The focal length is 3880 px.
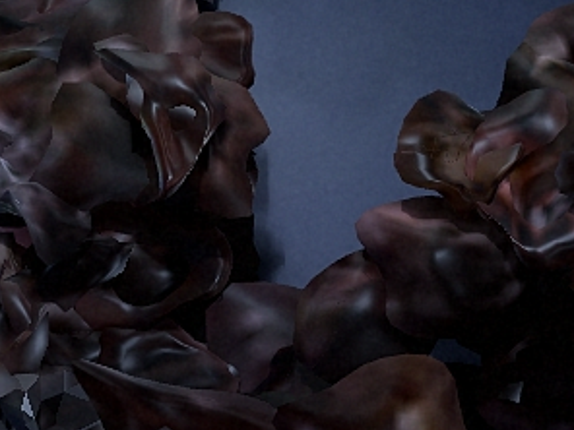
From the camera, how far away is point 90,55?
1.32 metres

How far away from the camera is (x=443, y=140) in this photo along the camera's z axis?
1.24m

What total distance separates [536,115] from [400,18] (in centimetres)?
18.0

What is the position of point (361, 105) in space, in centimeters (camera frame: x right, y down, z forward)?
(2.7, -3.9, 138.6)

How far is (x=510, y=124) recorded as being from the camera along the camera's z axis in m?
1.24

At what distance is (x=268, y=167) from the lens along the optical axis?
1.37 metres

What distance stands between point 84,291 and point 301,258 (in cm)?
8.9

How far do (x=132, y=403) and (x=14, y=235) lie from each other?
0.439 feet

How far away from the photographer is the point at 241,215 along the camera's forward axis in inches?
49.96

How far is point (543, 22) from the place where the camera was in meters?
1.27

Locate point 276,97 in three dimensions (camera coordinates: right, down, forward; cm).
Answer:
(-0.4, -4.2, 139.1)

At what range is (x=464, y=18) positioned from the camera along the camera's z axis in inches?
55.48

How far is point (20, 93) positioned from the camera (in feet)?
4.41

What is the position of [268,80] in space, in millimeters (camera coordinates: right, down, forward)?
(-7, -49, 1396)

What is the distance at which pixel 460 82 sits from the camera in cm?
139.0
